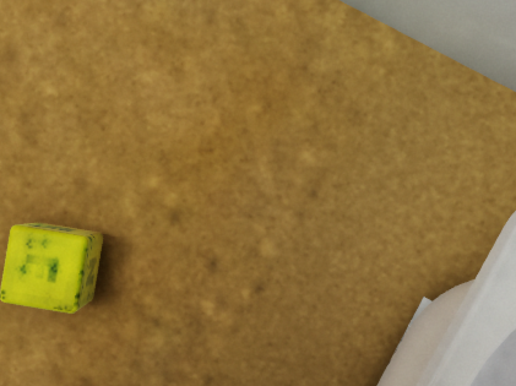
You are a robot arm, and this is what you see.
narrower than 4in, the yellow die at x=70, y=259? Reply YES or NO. YES
